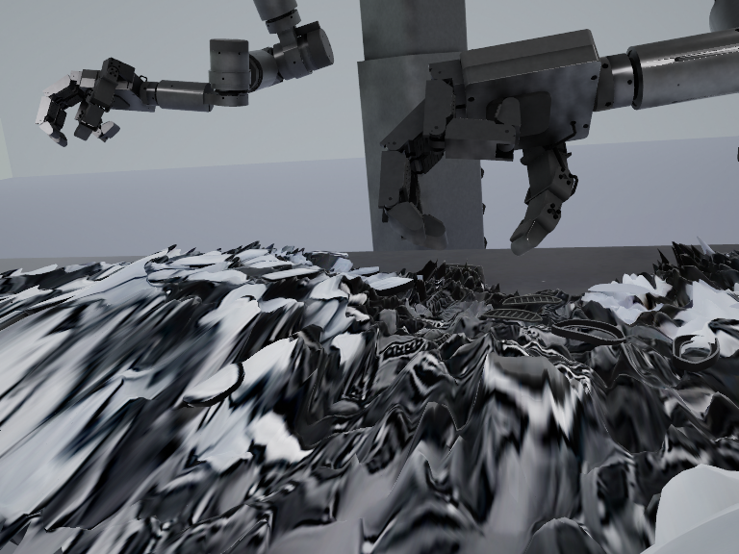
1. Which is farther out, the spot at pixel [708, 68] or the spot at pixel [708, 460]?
spot at pixel [708, 68]
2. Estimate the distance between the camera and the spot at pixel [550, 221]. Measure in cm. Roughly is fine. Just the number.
60
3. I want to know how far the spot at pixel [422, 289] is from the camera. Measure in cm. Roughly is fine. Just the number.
80
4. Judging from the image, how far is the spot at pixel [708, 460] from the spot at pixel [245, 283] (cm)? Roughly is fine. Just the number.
38
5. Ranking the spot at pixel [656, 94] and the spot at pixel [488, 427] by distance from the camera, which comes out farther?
spot at pixel [656, 94]
